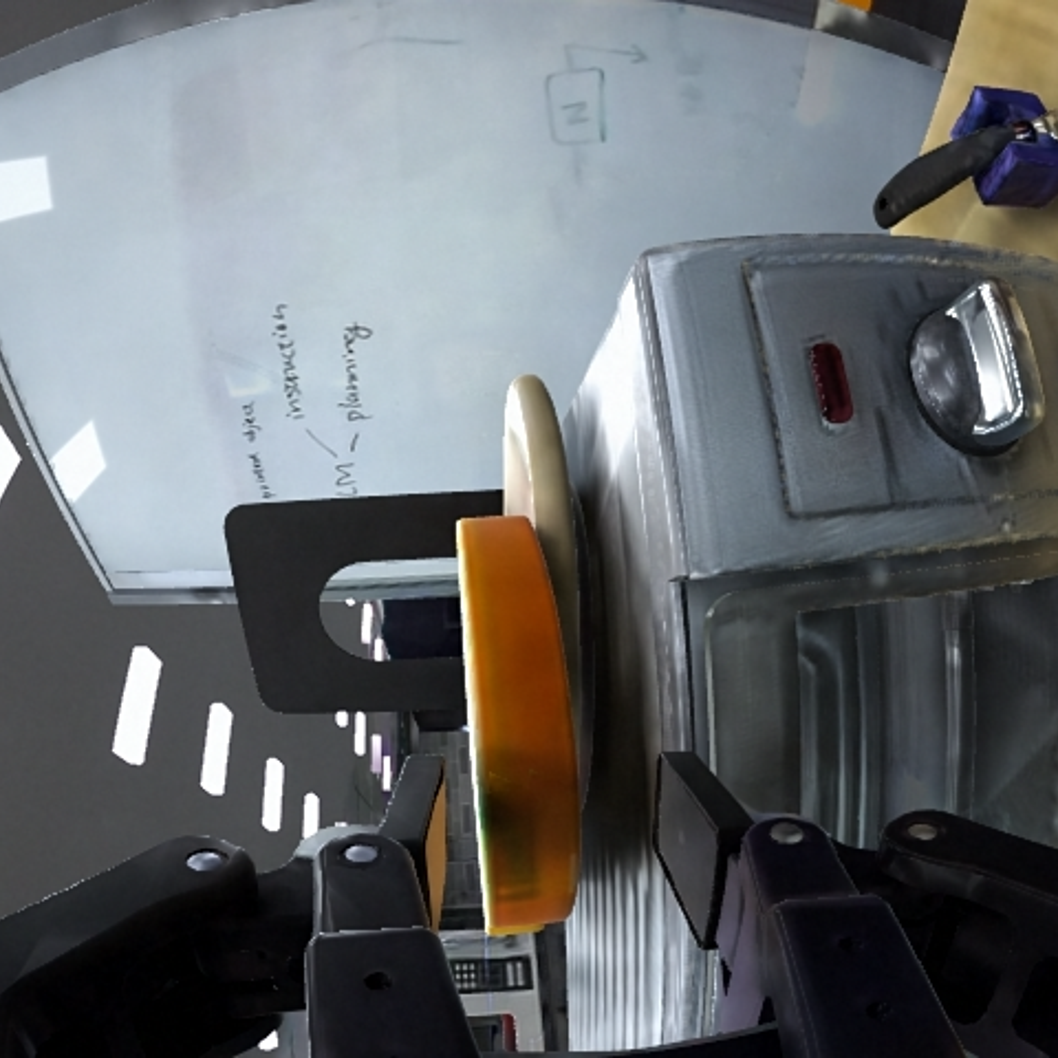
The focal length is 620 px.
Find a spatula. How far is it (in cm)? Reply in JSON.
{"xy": [1003, 146], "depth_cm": 18.3}
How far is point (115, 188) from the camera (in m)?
0.654
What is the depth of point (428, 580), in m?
1.228
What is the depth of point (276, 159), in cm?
67.1
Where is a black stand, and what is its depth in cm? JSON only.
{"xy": [278, 571], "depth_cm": 28.6}
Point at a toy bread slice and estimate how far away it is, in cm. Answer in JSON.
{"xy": [527, 697], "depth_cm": 12.2}
